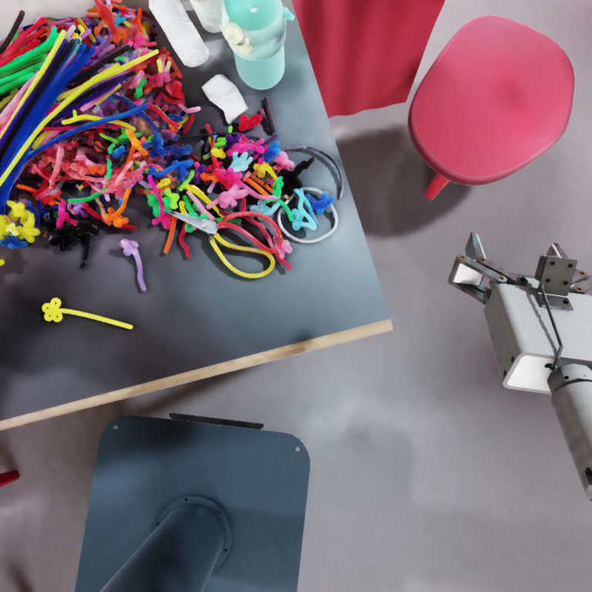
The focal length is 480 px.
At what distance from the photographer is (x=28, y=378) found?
72.2 cm

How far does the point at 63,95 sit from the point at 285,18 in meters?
0.341

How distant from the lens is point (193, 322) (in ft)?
2.393

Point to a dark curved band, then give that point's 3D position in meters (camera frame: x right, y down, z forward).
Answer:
(294,177), at (-0.003, -0.182, 0.737)

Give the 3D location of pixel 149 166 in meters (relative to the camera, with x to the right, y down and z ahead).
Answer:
(-0.218, -0.193, 0.711)

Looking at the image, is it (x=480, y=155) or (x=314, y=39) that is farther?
(x=480, y=155)

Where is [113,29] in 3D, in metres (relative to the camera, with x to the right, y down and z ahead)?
(-0.278, -0.406, 0.731)

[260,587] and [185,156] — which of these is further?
[260,587]

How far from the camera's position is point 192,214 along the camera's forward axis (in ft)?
2.408

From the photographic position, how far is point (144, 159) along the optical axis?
750 mm

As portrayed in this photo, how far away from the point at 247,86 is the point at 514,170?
0.721 meters

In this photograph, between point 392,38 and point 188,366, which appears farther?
point 392,38

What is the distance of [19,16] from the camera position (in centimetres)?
71.0

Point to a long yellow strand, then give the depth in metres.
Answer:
(53,112), 0.694 metres

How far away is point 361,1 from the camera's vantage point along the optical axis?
3.305 ft

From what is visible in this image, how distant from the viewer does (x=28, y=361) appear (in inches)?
28.56

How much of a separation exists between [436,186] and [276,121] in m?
0.776

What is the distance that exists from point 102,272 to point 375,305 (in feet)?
1.393

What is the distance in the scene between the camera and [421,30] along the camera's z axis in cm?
115.0
